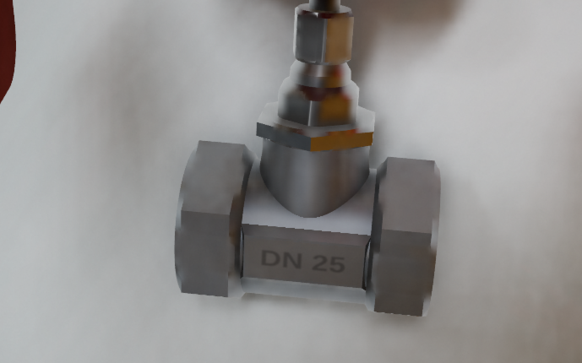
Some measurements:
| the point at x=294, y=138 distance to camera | 20.0 centimeters |
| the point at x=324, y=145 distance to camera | 19.9 centimeters |
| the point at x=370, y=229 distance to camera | 20.4 centimeters |
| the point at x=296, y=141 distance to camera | 20.0 centimeters |
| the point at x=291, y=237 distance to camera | 20.5 centimeters |
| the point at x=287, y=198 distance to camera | 20.6 centimeters |
